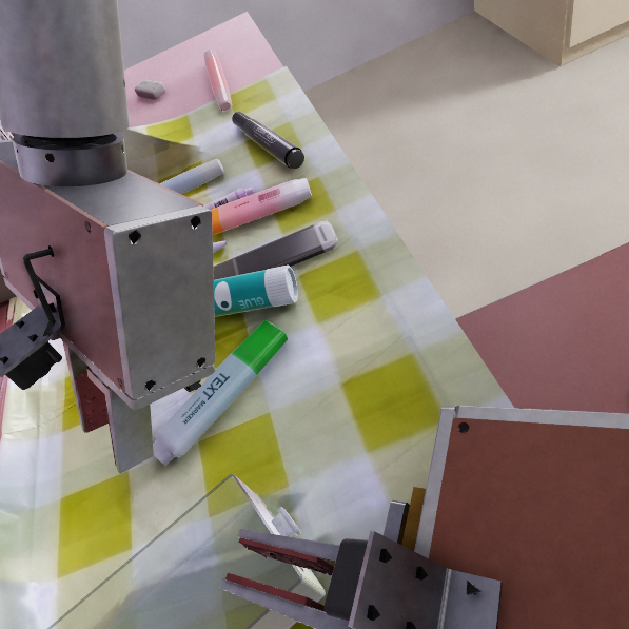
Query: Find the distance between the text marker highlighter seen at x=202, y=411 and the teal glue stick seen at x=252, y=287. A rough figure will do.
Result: ~4in
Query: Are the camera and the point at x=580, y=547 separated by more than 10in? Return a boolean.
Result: false
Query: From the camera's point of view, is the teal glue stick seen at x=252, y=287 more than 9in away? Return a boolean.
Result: true
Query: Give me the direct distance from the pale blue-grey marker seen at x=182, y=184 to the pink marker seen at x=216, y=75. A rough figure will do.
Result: ~8in
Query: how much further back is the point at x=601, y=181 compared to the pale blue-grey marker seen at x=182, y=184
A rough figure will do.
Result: ~31in
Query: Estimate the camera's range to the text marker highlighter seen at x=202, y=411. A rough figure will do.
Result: ~14in
